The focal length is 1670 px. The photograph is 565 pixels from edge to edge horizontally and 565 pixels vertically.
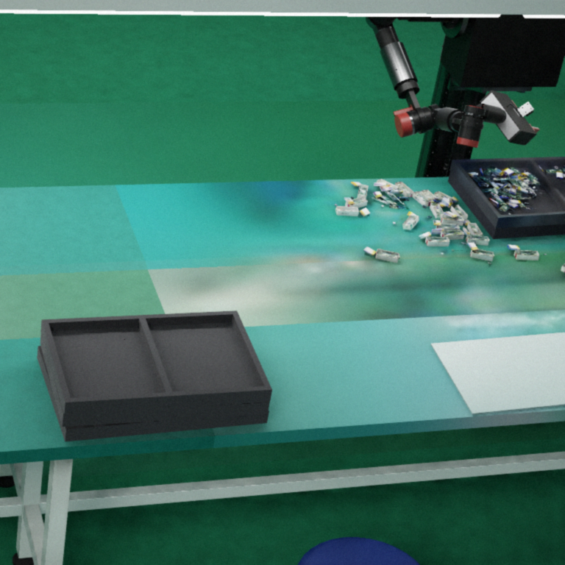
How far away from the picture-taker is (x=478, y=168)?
14.880 ft

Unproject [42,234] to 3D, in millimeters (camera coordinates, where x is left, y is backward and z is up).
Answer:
(580, -4030, 116)

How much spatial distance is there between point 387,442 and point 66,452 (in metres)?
1.423

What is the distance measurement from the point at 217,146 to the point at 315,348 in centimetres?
218.3

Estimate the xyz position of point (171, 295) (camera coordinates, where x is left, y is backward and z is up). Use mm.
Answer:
(259, -3903, -30)

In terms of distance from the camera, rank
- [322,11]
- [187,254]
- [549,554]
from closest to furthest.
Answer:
[322,11], [187,254], [549,554]

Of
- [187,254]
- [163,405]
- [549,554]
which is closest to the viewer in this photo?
[163,405]

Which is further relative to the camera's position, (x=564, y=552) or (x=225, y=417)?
(x=564, y=552)

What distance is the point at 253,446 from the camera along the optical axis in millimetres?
4509

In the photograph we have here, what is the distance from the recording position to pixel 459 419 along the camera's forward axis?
366.2 centimetres

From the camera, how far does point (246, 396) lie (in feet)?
11.396

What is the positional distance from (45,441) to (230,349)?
47.1 centimetres

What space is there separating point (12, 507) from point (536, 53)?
1878 millimetres

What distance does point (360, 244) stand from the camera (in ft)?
13.796

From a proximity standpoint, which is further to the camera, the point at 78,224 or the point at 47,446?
the point at 78,224

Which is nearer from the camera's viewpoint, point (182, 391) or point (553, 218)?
point (182, 391)

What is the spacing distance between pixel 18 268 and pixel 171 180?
1767mm

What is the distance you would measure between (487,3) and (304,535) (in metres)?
1.573

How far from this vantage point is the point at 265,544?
4.196 m

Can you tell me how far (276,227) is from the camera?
421.3cm

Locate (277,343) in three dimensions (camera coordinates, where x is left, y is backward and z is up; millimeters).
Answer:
(11, -3792, -138)

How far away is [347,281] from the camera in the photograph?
4.064 meters

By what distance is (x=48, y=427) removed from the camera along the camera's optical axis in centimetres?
342.7
